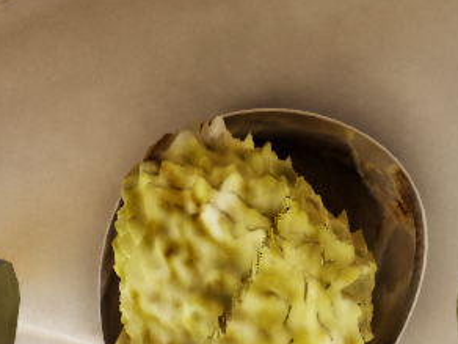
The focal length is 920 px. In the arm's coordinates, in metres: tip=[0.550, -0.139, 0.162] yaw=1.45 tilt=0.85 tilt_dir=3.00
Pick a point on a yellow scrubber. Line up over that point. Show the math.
Yellow scrubber: at (198, 241)
Going straight down, the gripper lands at: (229, 218)
Gap right in the picture ~ -0.007 m
Gap up in the picture ~ -0.006 m
Picture right, in the arm's axes = (cos(yaw), sin(yaw)) = (cos(1.45), sin(1.45)) = (0.121, 0.993)
Picture up, in the arm's axes = (-sin(yaw), cos(yaw)) = (-0.993, 0.121)
Move = gap right * picture right + gap up * picture up = -0.007 * (0.121, 0.993) + (-0.006) * (-0.993, 0.121) = (0.005, -0.008) m
Target = tip + move = (0.550, -0.139) + (0.005, -0.008) = (0.555, -0.147) m
Distance to move = sqrt(0.005**2 + (-0.008)**2) = 0.009 m
Lined up already (within 0.02 m)? 0.009 < 0.02, so yes
